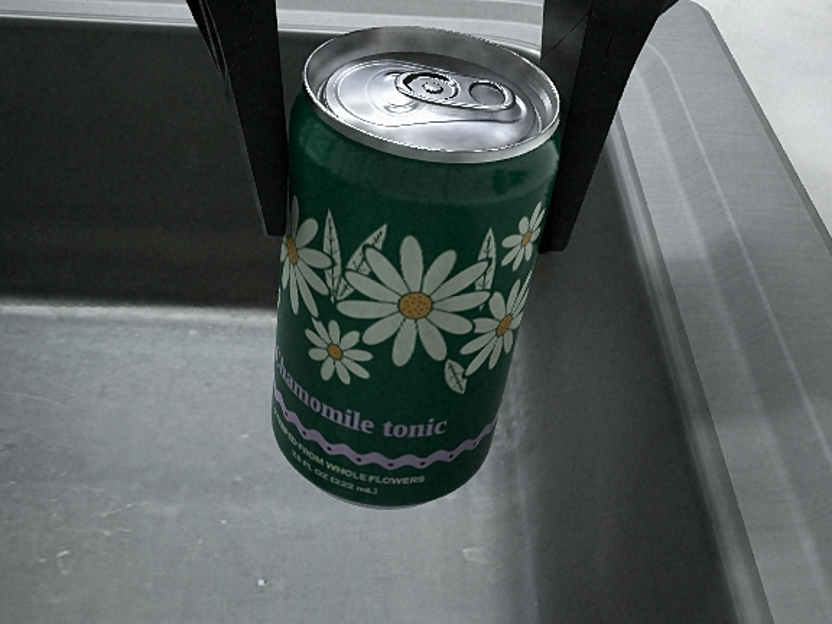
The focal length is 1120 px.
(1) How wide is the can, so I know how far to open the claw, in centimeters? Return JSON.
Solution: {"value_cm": 5.5}
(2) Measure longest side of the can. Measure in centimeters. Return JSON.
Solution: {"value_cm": 11.1}
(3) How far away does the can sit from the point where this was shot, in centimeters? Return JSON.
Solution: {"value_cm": 21.0}
